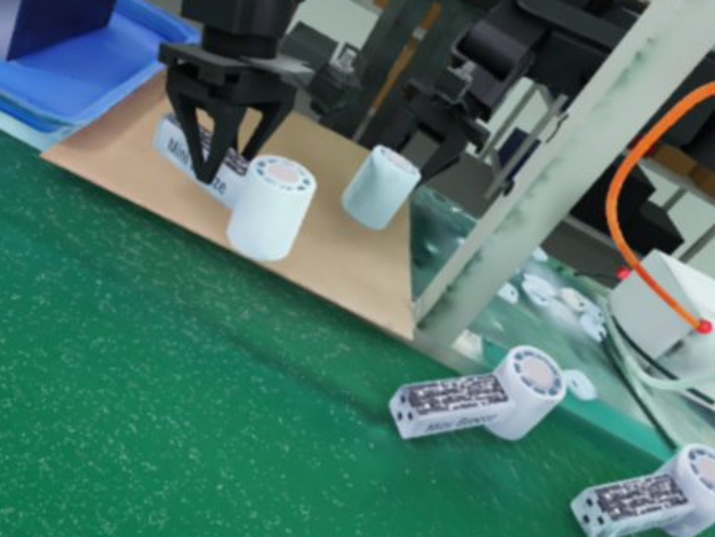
Relative to the camera, the blue plastic tray at <52, 84> sits at a depth of 53 centimetres.
From the blue plastic tray at <52, 84> to point <82, 214> it is 15 centimetres.
The camera is separated from point <386, 156> by 56 centimetres.
Point <134, 446> appears at a camera distance of 37 centimetres.
Between point <603, 36> and point <82, 214>, the one closer to the camera is point <82, 214>.
Straight-line distance, point <603, 36> to point <386, 156>: 27 centimetres.
